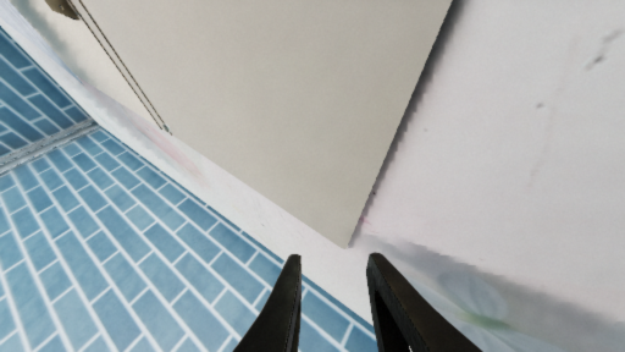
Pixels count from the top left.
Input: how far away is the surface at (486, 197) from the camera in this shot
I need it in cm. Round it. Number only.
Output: 7
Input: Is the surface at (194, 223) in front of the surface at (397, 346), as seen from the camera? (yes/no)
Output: no
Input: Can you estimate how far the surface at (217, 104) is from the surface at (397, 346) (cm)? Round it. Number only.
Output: 14
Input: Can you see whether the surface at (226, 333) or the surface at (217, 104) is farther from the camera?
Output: surface at (226, 333)
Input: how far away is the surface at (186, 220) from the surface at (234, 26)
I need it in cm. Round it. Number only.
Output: 50
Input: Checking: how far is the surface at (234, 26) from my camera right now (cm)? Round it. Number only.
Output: 8
